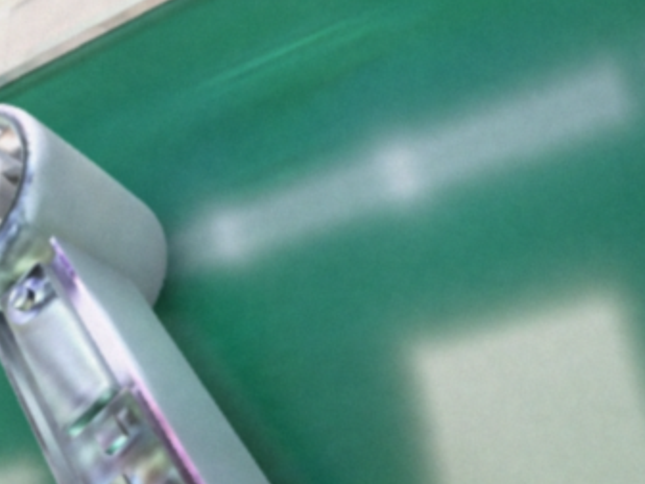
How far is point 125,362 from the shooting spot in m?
0.171

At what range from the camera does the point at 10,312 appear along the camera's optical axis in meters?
0.193

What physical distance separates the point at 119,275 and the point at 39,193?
3.6 cm

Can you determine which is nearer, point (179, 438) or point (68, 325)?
point (179, 438)

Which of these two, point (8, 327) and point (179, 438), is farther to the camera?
point (8, 327)

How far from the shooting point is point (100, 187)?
22.0cm

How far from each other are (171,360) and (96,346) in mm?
21

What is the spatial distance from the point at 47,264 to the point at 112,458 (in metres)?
0.062

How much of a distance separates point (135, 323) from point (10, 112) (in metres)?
0.069

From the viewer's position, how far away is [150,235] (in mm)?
237

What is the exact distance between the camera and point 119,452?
0.534ft

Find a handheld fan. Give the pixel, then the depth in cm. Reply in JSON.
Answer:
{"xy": [31, 258], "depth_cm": 19.7}

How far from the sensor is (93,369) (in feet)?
0.567

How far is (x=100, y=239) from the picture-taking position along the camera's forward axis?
8.44 inches

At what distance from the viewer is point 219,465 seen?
0.162 metres

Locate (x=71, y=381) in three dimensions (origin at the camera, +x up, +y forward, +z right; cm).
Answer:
(-3.2, 17.4, -5.7)

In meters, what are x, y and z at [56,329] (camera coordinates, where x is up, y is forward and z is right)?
(-0.021, 0.183, -0.064)
